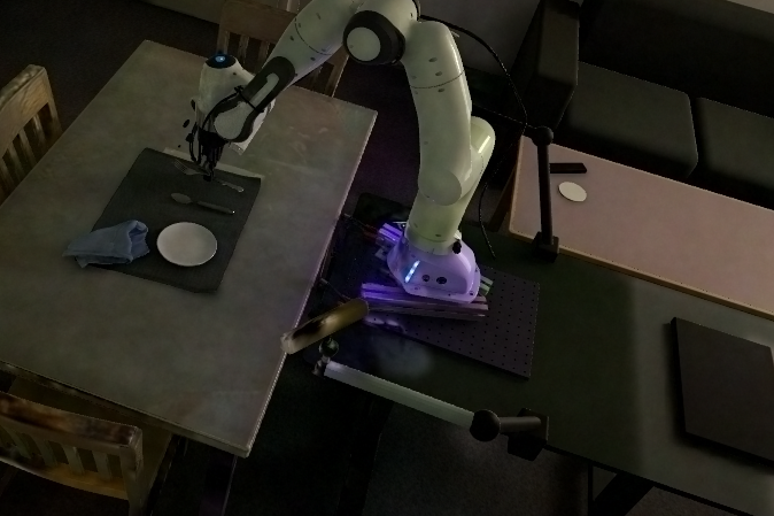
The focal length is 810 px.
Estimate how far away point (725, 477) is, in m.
1.727
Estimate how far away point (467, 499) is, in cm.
240.5
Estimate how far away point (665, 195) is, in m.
2.889
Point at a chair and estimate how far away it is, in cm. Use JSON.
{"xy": [125, 462], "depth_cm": 150.9}
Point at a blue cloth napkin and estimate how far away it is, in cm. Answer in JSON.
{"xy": [87, 246], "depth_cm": 183.5}
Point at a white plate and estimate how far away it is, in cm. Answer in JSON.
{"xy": [184, 244], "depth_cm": 192.6}
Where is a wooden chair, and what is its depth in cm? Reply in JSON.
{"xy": [12, 105], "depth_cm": 203.7}
